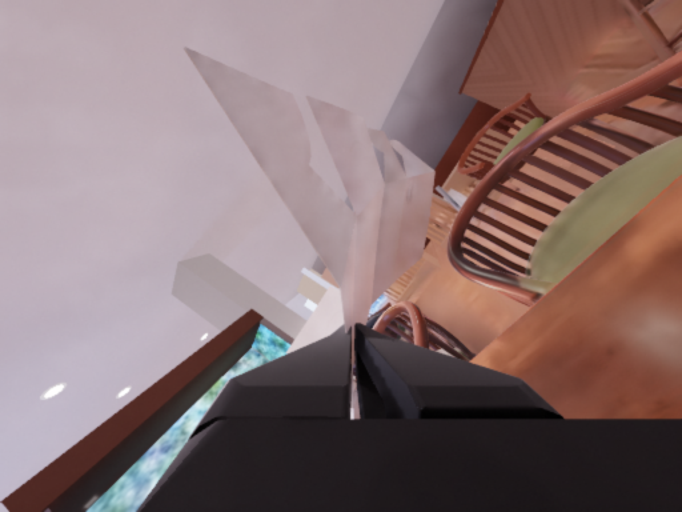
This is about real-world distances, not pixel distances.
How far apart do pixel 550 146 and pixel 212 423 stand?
107.7 centimetres

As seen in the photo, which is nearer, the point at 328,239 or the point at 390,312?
the point at 328,239

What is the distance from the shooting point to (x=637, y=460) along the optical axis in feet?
0.07

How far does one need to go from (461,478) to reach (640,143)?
105.0 centimetres

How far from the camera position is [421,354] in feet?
0.15

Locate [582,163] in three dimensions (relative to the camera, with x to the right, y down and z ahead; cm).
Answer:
(78.9, -30.2, 70.6)

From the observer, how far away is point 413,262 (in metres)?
0.39

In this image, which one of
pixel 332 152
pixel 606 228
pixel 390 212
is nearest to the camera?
pixel 332 152

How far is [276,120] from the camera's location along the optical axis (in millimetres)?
69

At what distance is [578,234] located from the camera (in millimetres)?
631

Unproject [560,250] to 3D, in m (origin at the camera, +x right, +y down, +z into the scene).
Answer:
(0.672, -0.018, 0.664)

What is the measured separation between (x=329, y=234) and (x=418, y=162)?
0.32 metres

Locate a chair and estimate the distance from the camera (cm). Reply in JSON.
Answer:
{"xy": [632, 180], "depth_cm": 57.2}

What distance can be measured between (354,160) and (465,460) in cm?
14.9

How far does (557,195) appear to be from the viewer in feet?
2.56

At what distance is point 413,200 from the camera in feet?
1.03

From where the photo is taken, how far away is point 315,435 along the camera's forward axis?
24 millimetres
